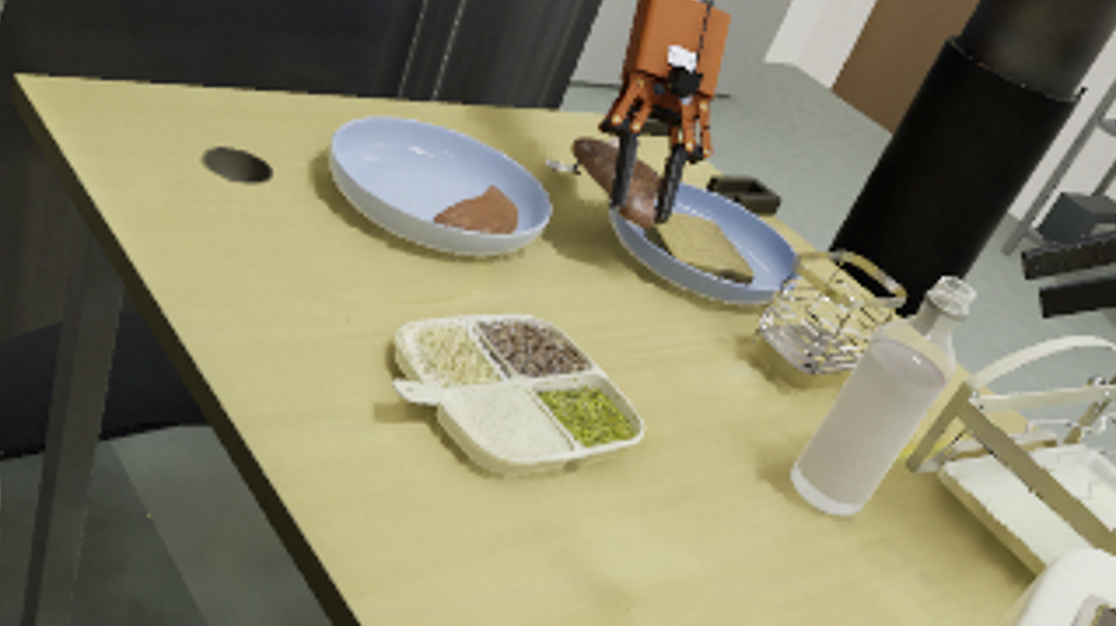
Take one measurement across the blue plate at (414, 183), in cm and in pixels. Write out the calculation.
Real size ≈ 21.0 cm
Edges: (329, 151), (545, 223)
Size in the image = √((545 - 329)² + (223 - 151)²) = 228 px
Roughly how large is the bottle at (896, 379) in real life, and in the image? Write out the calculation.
Real size ≈ 19.9 cm
Edges: (812, 506), (961, 282)
Size in the image = √((961 - 812)² + (506 - 282)²) = 269 px
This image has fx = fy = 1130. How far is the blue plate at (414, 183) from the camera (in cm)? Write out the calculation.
Distance = focal length × real size / size in the image = 1130 × 21.0 / 228 = 104.1 cm
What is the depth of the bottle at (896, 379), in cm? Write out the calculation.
Distance = focal length × real size / size in the image = 1130 × 19.9 / 269 = 83.6 cm
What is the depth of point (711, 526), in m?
0.812
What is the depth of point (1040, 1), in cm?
114.1
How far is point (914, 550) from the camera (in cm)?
87.8
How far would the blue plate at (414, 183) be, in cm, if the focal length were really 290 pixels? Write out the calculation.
Distance = focal length × real size / size in the image = 290 × 21.0 / 228 = 26.7 cm
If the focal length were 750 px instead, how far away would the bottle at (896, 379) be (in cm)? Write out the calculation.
Distance = focal length × real size / size in the image = 750 × 19.9 / 269 = 55.5 cm
